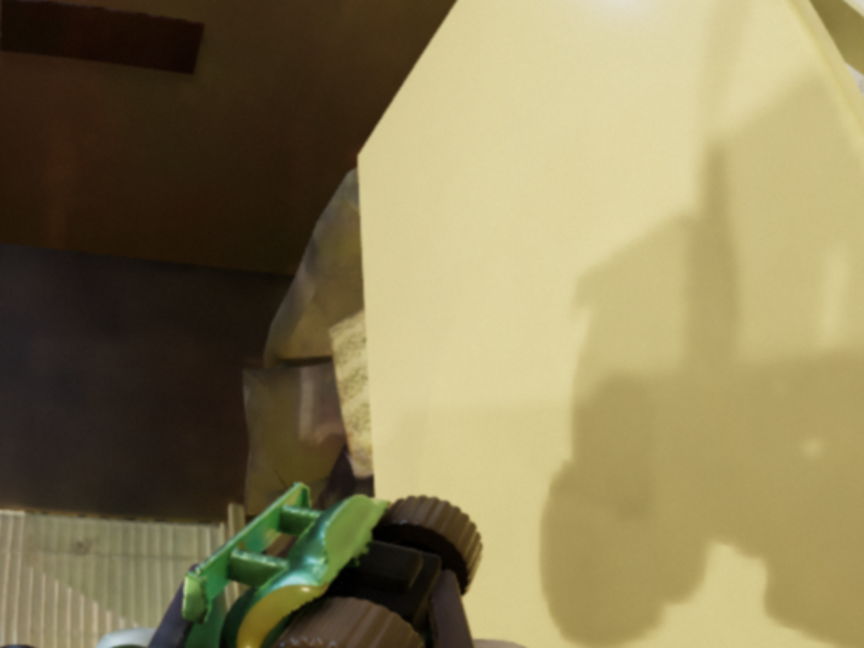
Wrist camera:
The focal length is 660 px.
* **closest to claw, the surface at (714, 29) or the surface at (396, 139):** The surface at (714, 29).
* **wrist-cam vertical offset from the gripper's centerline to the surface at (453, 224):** 8.8cm up.
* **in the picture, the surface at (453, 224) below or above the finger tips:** Above.
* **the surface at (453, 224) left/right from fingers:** 4.2cm right.
